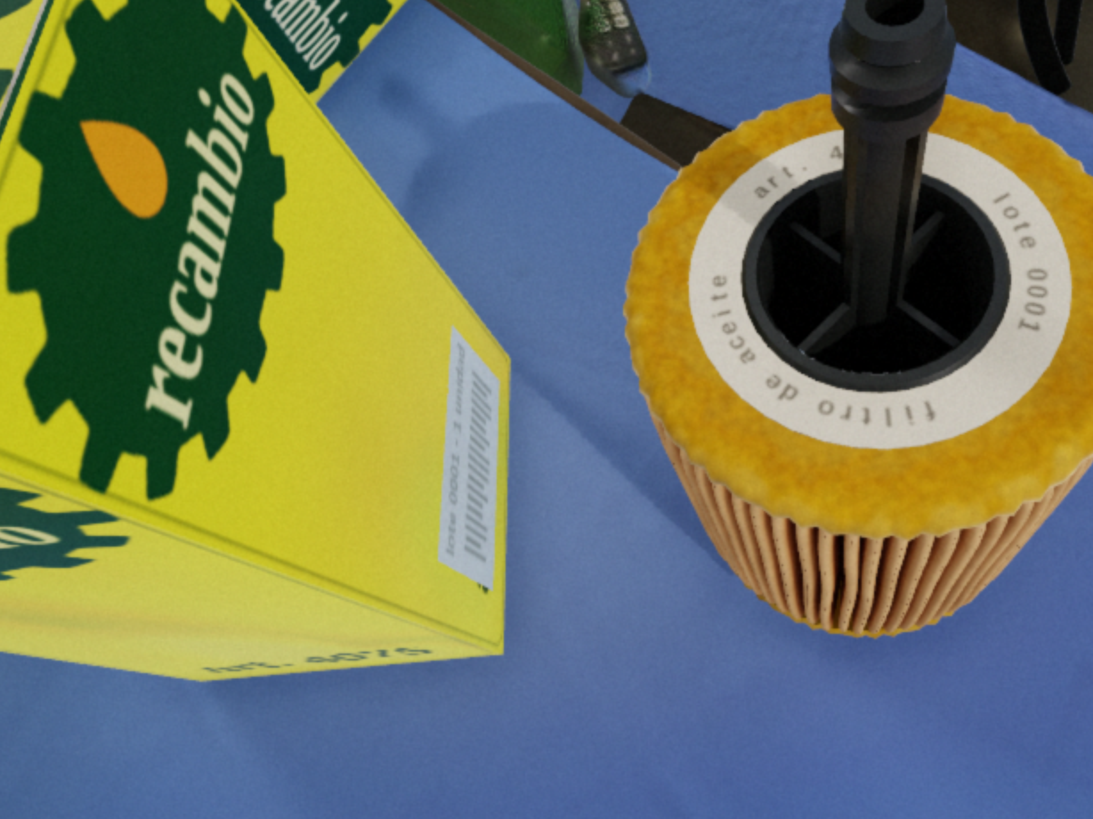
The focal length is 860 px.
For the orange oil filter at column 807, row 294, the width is 65 mm.
